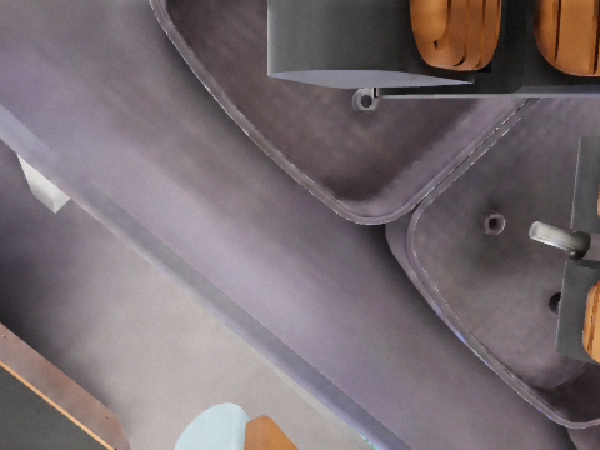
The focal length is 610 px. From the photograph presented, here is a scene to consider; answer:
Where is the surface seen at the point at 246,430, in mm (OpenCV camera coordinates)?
(-8, 30, 88)

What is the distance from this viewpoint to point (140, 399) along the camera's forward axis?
2.846 ft

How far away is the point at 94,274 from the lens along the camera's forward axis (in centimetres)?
85.6

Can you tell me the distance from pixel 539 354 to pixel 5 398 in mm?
537

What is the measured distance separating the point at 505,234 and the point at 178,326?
0.788 m

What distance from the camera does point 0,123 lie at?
0.415 ft

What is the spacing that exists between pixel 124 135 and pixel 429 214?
0.074 m

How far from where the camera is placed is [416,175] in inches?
5.55

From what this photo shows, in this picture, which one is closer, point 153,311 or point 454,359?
point 454,359

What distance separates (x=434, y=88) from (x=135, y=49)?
0.294 feet

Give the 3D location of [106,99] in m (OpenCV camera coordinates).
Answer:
(-0.042, -0.027, 0.133)

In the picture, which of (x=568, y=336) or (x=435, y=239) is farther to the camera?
(x=435, y=239)

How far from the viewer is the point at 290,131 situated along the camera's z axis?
14.2 centimetres

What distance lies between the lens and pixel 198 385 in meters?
0.899

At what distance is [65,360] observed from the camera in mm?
835

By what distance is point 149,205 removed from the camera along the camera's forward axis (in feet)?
0.443

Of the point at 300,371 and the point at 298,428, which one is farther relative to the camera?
the point at 298,428

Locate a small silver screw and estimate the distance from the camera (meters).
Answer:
[578,243], 0.131 meters
